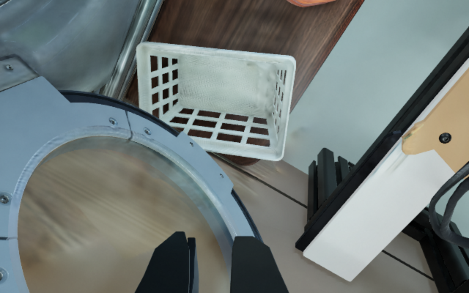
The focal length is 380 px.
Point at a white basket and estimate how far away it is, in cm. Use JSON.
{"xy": [204, 91], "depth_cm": 42.2}
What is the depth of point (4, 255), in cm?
16.7
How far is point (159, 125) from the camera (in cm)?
32.5
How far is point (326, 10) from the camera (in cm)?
36.7
